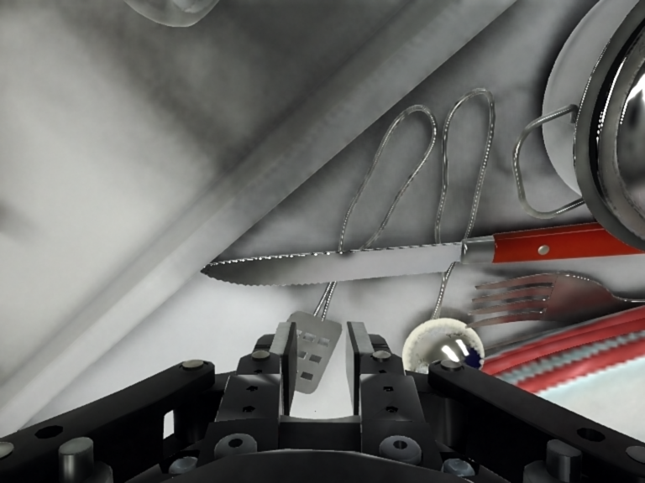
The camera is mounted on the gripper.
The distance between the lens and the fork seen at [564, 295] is 8 inches.
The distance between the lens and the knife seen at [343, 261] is 8 inches.
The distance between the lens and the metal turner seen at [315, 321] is 8 inches.
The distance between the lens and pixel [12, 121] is 7 inches.
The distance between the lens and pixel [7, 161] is 7 inches.
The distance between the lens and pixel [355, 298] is 8 inches.
